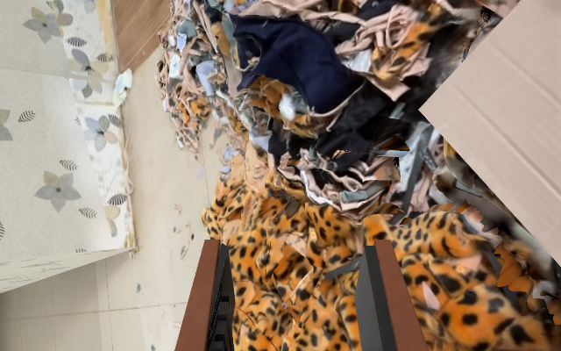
Query: How far is the navy cloth scrap at (323, 84) displaced sideways from the gripper fingers in millimetres?
Result: 44 mm right
Query: How far away is pixel (422, 284) from the hand's fingertips in millimetres?
Result: 331 mm
Query: For alignment with pixel (474, 161), would you move the gripper left or right?
Result: Right
Query: Along the line the hand is pointing, how far ahead of the fingertips does the navy cloth scrap at (323, 84) lie in millimetres?
Result: 364 mm
Query: How far would my fingertips travel in a straight line to get to pixel (557, 36) in millimetres?
Result: 342 mm
Query: Tell me how much farther the gripper must advance to line up with pixel (474, 161). Use millimetres.
Result: 224 mm
